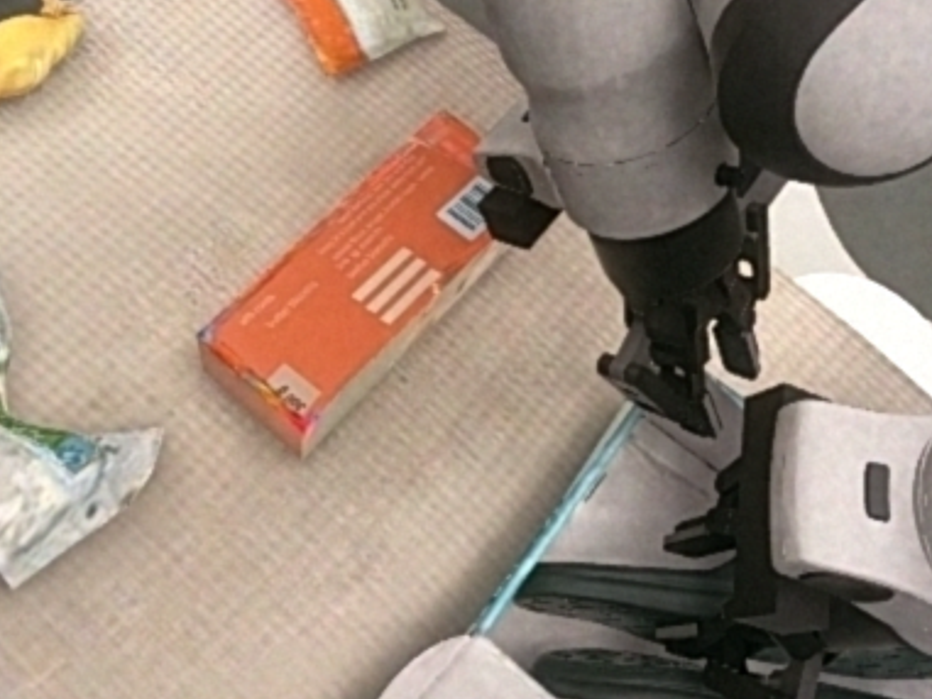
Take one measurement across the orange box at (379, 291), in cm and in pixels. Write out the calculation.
Real size ≈ 9.4 cm
Edges: (315, 227), (423, 334)
Size in pixels = sqrt((423 - 315)^2 + (334 - 227)^2) = 152 px
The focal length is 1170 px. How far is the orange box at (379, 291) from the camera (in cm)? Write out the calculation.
Distance = focal length * real size / size in pixels = 1170 * 9.4 / 152 = 72.4 cm
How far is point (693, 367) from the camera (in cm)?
60.5
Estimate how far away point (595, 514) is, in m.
0.71
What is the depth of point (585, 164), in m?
0.51
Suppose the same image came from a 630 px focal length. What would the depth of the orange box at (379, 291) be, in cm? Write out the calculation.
Distance = focal length * real size / size in pixels = 630 * 9.4 / 152 = 39.0 cm
